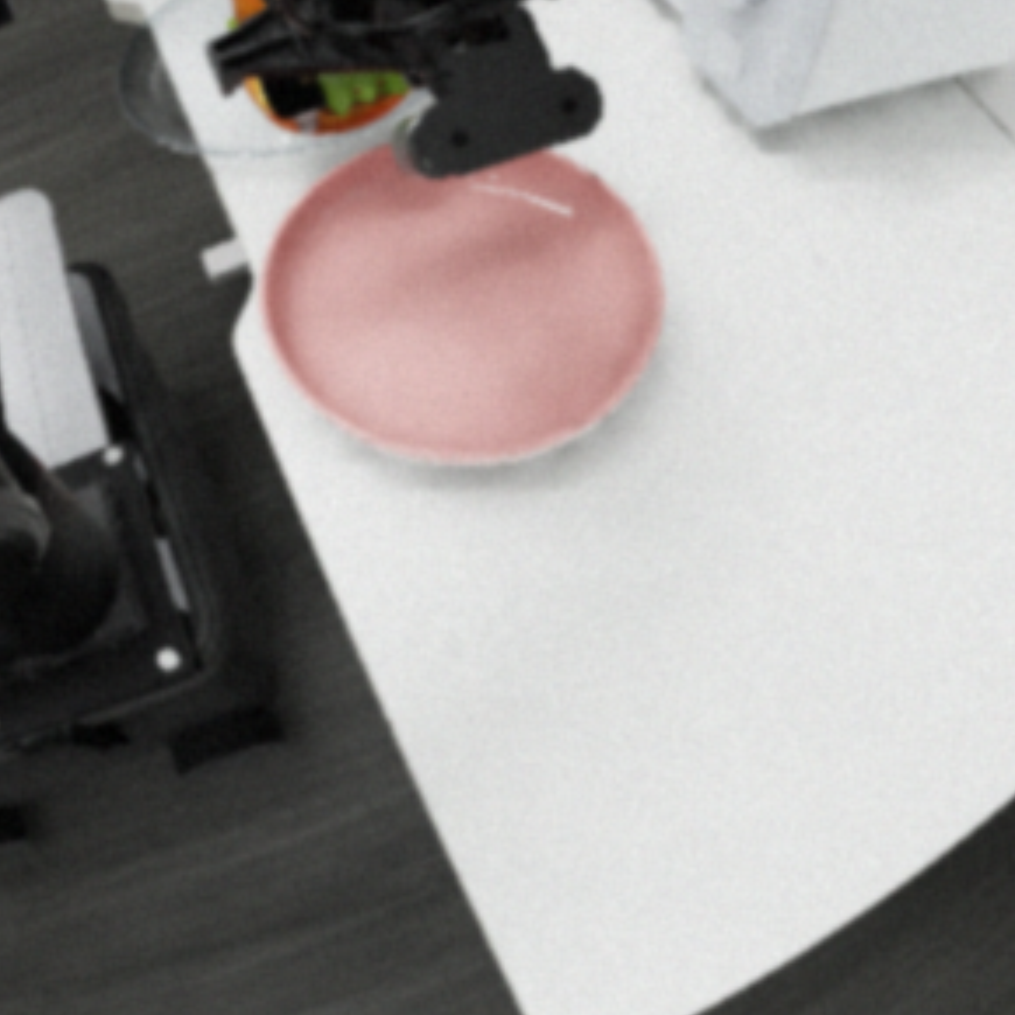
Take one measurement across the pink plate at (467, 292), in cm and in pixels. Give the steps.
True size ≈ 20.7 cm
Edge pixels: (259, 301), (664, 310)
Apparent size = √((664 - 259)² + (310 - 301)²) = 405 px
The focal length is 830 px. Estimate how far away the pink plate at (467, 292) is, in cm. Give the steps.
Depth = focal length × true size / apparent size = 830 × 20.7 / 405 = 42.4 cm
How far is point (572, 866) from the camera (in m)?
0.33
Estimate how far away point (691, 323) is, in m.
0.43
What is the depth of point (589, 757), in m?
0.34
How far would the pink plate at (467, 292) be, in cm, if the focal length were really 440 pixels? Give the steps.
Depth = focal length × true size / apparent size = 440 × 20.7 / 405 = 22.5 cm
